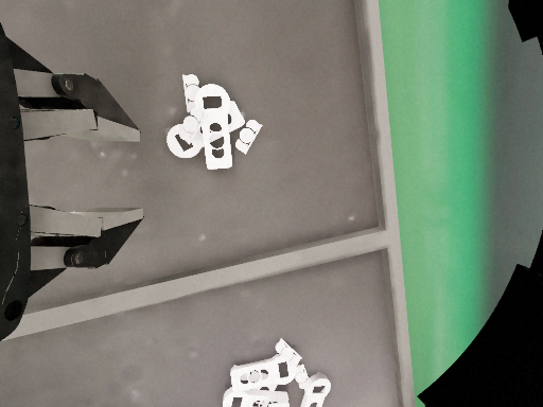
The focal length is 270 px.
### Pixel x=75, y=99 or pixel x=269, y=167, farther from camera?
pixel x=269, y=167

### depth of the white perforated slab at pixel x=214, y=116
Measure in cm.
18.9 centimetres

### Camera distance of pixel x=170, y=104, in cm?
19.5 centimetres

### How far is it from pixel x=173, y=103 over to the small white triple disc at pixel x=248, y=133, in cm?
5.8 centimetres

### Tell me the distance from the viewpoint to the small white triple disc at pixel x=248, y=133. Measure in cm.
20.3 centimetres

### Estimate the camera's range to pixel x=292, y=207. Measure in cm.
22.2 centimetres

### Estimate depth: pixel x=372, y=122. Measure in cm.
21.0 centimetres

### Depth of pixel x=255, y=160 from the viewer, in cm?
21.0 centimetres

